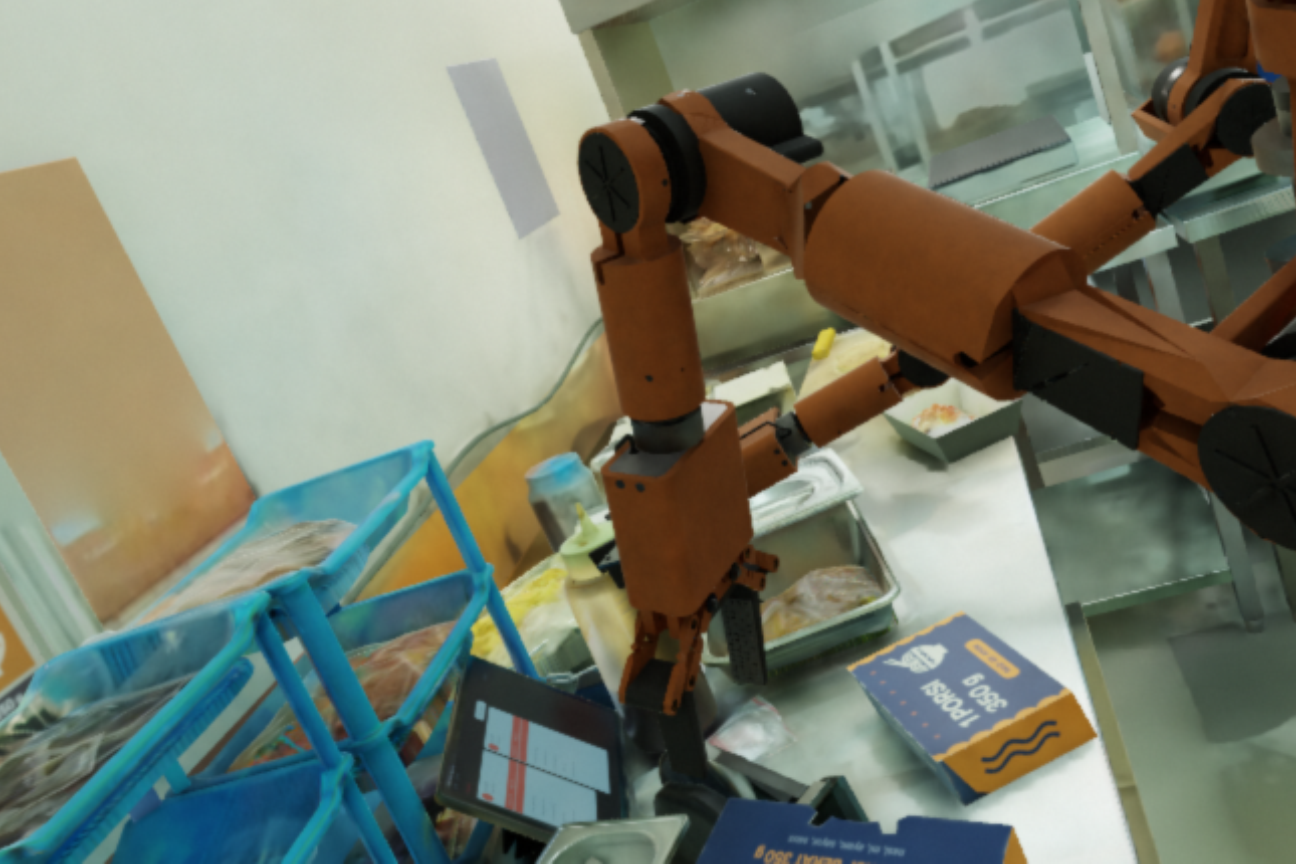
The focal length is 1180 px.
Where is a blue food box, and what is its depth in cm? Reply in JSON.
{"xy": [1013, 722], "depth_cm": 82.9}
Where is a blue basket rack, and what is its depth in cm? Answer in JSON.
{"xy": [324, 639], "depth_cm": 86.2}
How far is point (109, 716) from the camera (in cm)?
79.5
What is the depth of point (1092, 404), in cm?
40.1
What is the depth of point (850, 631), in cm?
110.0
